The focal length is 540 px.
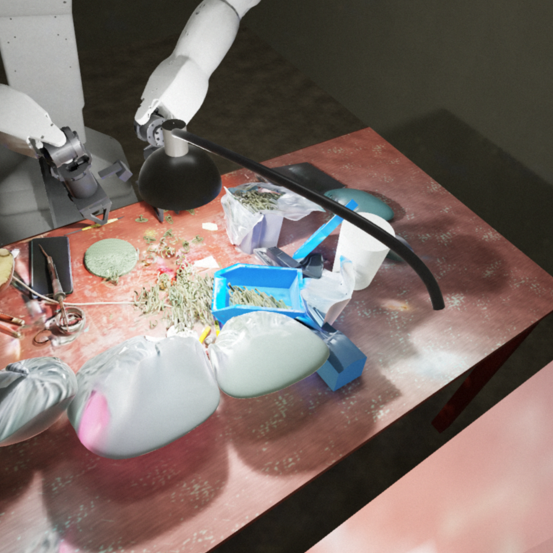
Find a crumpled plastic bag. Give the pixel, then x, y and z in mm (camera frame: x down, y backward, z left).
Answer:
(333,298), at (46, -1110, -117)

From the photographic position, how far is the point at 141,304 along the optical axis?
112.3 cm

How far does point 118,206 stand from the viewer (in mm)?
2007

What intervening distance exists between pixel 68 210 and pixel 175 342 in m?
1.06

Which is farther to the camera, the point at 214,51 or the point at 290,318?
the point at 214,51

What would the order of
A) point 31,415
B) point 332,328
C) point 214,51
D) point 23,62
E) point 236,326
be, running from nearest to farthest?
point 31,415 < point 236,326 < point 332,328 < point 214,51 < point 23,62

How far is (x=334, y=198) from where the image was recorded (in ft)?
4.53

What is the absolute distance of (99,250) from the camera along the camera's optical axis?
119.1 centimetres

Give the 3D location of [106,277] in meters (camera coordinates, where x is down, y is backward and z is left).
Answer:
(0.003, -1.153, 0.364)

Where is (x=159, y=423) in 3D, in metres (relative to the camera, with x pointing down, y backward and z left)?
(0.236, -0.871, 0.188)

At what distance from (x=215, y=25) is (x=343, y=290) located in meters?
0.63

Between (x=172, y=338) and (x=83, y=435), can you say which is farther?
(x=172, y=338)

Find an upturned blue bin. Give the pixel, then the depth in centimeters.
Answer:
(316, 237), 115.5 centimeters

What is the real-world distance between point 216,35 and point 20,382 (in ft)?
2.61

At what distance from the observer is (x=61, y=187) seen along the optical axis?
1727 millimetres

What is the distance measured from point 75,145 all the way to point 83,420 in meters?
0.51

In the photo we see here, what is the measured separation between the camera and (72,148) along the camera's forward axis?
1.03m

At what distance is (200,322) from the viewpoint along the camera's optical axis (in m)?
1.11

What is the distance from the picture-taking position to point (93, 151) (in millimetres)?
1911
